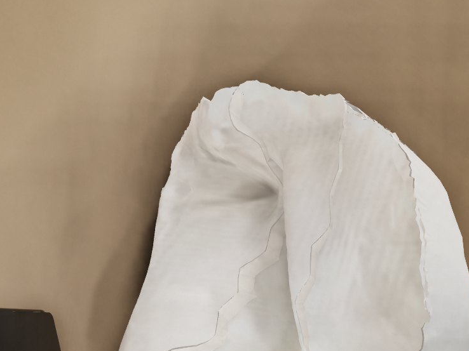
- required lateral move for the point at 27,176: left
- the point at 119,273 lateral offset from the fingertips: 0.030 m to the left
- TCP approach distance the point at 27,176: 0.024 m
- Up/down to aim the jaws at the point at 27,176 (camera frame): up
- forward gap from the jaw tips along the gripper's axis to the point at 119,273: 0.015 m
